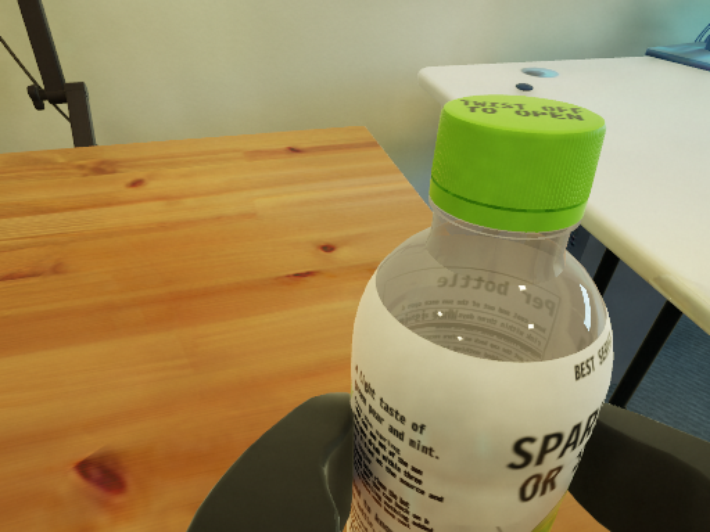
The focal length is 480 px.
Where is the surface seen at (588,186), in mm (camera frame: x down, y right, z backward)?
(-14, 42, -86)

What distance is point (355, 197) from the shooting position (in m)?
0.529

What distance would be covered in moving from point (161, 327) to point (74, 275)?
111mm

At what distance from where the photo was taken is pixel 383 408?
0.339ft

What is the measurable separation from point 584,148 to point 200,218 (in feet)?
1.479

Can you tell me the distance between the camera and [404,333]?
9.6 centimetres

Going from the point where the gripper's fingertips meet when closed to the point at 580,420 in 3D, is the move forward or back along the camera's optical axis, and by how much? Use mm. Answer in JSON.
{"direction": "back", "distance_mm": 54}

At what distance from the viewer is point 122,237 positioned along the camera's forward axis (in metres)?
0.454

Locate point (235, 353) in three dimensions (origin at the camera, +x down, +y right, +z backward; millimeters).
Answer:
(63, -86, -343)

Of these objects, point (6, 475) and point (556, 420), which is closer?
point (556, 420)

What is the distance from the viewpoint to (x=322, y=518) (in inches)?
2.91

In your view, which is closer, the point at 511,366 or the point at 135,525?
the point at 511,366

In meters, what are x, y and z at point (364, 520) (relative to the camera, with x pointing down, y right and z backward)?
(0.070, 0.002, -0.131)

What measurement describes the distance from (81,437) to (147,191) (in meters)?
0.306

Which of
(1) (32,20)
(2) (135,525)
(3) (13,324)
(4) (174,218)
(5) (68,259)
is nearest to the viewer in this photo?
(2) (135,525)

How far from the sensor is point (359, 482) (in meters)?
0.128

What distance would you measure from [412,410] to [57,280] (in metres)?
0.402

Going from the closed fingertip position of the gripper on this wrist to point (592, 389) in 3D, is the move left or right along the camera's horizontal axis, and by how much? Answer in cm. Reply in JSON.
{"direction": "right", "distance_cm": 1.8}

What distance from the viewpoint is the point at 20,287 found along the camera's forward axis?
393 millimetres

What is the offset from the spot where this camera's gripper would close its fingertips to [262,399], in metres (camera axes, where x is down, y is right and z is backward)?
(0.039, -0.089, -0.164)

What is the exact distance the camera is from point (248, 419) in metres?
0.301

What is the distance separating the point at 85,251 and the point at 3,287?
6.8cm

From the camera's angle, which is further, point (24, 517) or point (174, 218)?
point (174, 218)

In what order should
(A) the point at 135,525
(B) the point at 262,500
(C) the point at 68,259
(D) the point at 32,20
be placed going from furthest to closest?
(D) the point at 32,20 → (C) the point at 68,259 → (A) the point at 135,525 → (B) the point at 262,500

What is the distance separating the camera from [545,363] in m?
0.089

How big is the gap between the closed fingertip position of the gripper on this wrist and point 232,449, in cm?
18.0

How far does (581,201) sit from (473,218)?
20mm
